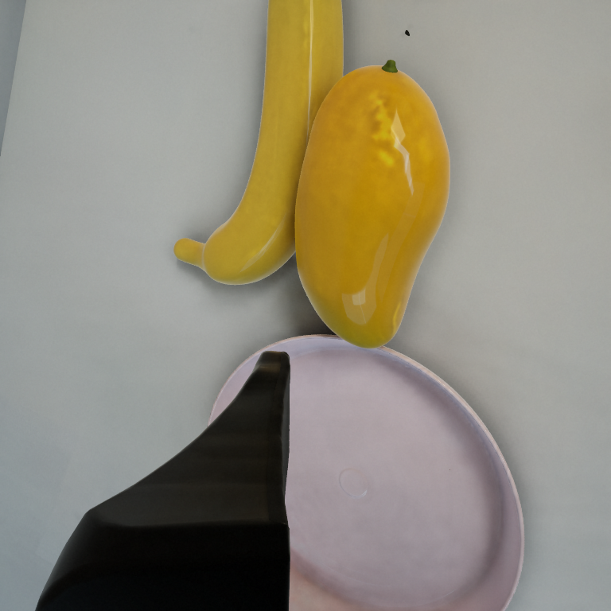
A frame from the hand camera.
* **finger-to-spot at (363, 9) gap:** 8 in
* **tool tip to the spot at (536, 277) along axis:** 4 in
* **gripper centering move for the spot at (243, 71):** left: 3 in, then up: 3 in
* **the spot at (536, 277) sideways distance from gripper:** right: 3 in
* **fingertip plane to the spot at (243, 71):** 8 in
